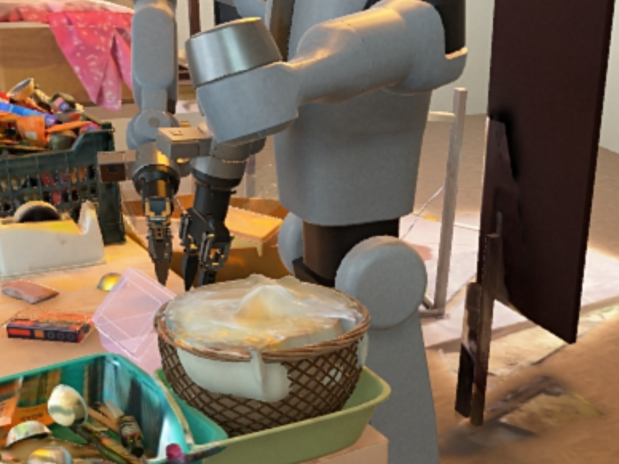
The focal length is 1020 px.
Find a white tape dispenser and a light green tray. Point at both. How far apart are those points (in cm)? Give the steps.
White tape dispenser: pixel (10, 259), depth ~ 184.0 cm
Light green tray: pixel (291, 452), depth ~ 127.3 cm
Offset across the image ~ 65.7 cm
Depth offset = 184.0 - 127.3 = 56.7 cm
Straight-line distance = sqrt(offset across the image**2 + depth offset**2) = sqrt(65.7**2 + 56.7**2) = 86.8 cm
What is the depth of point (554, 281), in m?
2.476
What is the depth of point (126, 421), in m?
1.323
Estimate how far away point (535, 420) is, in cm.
288.6
